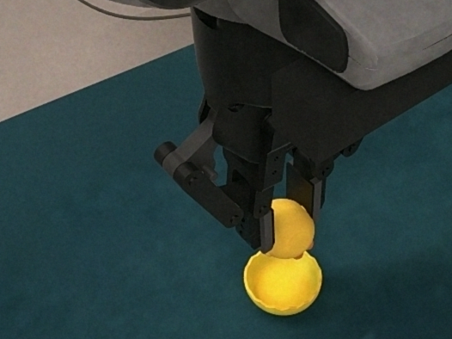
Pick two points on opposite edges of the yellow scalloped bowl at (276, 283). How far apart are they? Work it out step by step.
Physical span ≈ 4.6 cm
Edges: (245, 283), (321, 283)
Apparent span = 321 − 245 = 76 px
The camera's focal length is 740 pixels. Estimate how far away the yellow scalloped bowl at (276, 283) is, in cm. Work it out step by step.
Distance = focal length × physical span / apparent span = 740 × 4.6 / 76 = 44.8 cm
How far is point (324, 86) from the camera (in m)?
0.246
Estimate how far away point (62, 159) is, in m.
0.577
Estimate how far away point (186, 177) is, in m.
0.330
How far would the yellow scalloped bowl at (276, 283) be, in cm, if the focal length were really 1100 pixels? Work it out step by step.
Distance = focal length × physical span / apparent span = 1100 × 4.6 / 76 = 66.6 cm
